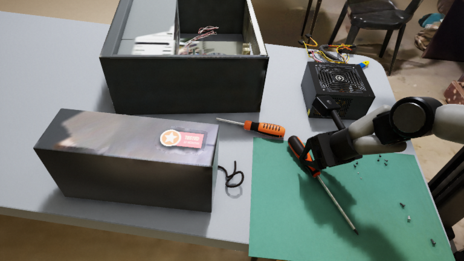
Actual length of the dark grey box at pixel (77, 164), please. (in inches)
12.1
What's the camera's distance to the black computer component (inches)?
32.1
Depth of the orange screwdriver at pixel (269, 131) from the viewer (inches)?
29.1
